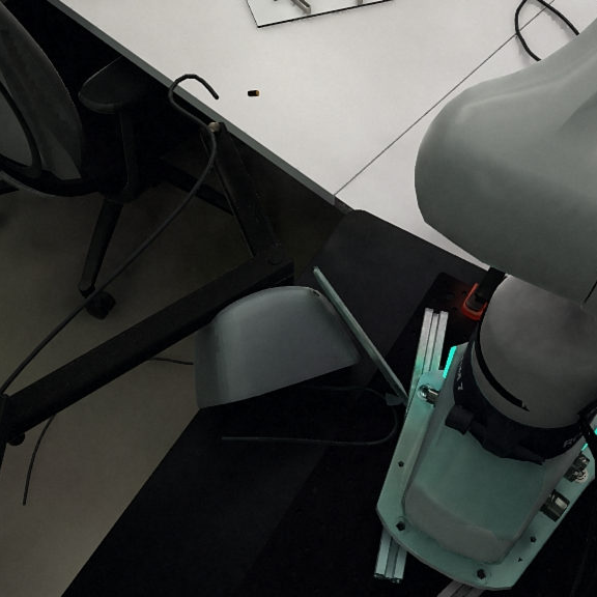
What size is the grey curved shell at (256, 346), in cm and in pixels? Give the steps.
Physical size ≈ 15.2 cm
Opposite edges: (193, 368), (340, 318)
Size in pixels = √((340 - 193)² + (368 - 318)²) = 155 px
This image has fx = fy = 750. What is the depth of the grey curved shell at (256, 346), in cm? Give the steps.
Depth = focal length × physical size / size in pixels = 750 × 15.2 / 155 = 73.5 cm
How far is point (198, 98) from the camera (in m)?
1.224
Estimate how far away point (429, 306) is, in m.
0.838
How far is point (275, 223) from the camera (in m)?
2.004
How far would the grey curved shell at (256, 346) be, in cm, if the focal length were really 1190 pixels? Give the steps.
Depth = focal length × physical size / size in pixels = 1190 × 15.2 / 155 = 116.7 cm
